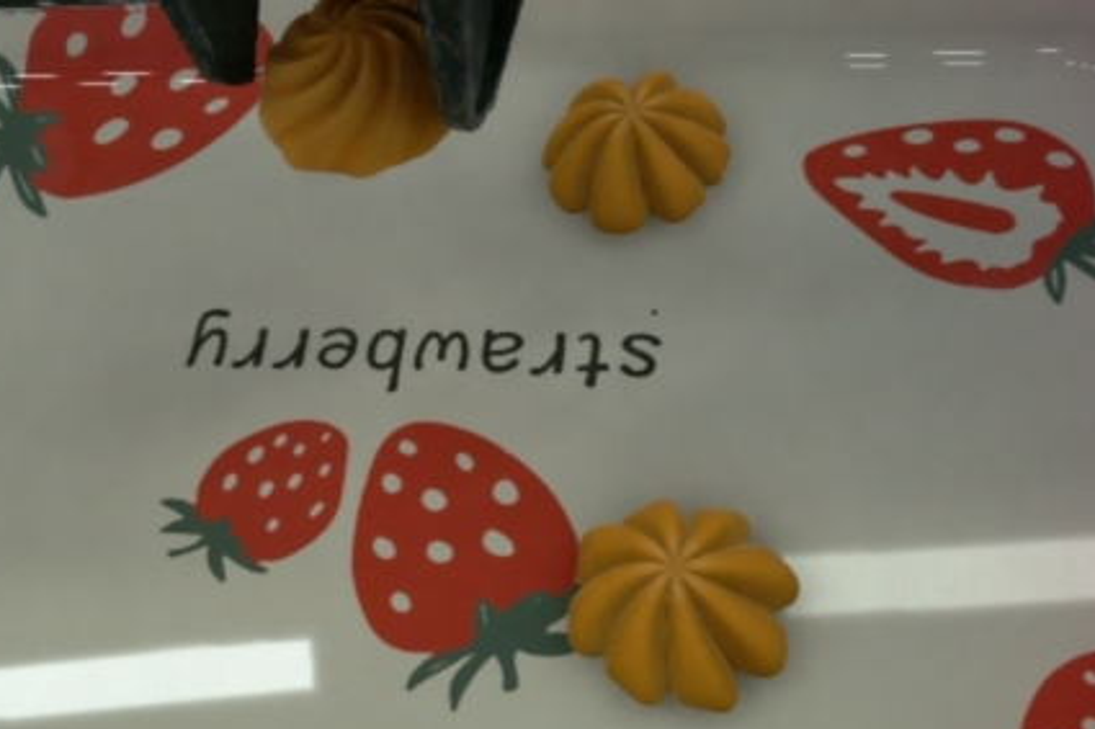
* **the orange flower cookie at x=684, y=573 - width:** 1.5 inches.
* **the orange flower cookie at x=684, y=573 distance from lens:** 11.9 inches.
